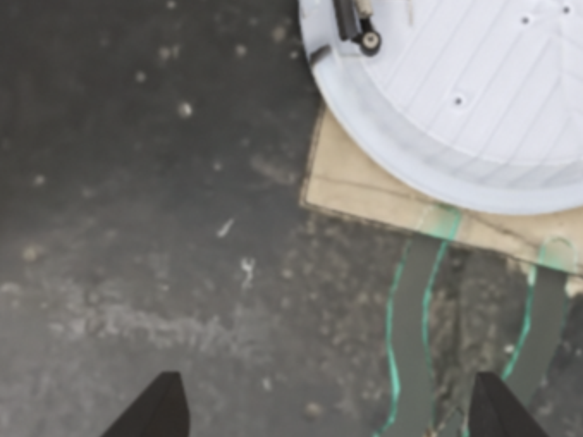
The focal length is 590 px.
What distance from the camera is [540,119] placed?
0.206m

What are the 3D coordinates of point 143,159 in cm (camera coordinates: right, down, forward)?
(-6.0, -2.5, 24.8)

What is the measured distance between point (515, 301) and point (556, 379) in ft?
0.114

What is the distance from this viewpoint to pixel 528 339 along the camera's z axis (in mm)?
230

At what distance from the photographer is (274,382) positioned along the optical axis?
0.239m

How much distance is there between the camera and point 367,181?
0.235m

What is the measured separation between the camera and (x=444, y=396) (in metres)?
0.233

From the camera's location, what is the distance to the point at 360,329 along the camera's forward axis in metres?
0.237

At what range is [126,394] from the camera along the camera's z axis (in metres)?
0.244

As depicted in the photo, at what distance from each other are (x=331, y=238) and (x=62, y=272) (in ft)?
0.362

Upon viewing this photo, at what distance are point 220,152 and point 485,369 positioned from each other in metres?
0.140

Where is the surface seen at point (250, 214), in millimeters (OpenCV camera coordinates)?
(-16, -2, 243)

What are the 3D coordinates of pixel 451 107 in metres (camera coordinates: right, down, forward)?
(0.059, -0.041, 0.209)

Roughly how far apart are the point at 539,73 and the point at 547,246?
2.71 inches

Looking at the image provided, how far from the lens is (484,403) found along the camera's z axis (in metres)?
0.091

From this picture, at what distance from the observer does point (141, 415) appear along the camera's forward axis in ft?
0.287

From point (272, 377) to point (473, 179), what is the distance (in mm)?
113
